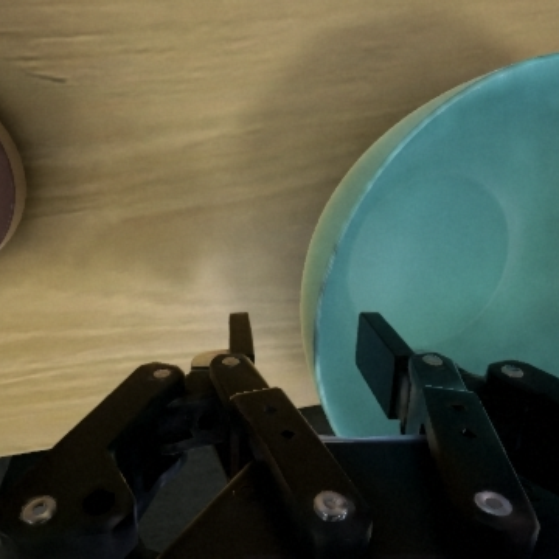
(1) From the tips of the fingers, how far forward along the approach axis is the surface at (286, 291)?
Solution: About 50 mm
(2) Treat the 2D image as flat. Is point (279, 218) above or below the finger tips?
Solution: Above
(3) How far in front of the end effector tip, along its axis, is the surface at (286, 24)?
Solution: About 50 mm
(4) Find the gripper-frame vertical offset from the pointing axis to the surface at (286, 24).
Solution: Up by 114 mm
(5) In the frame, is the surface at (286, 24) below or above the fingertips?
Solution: Above
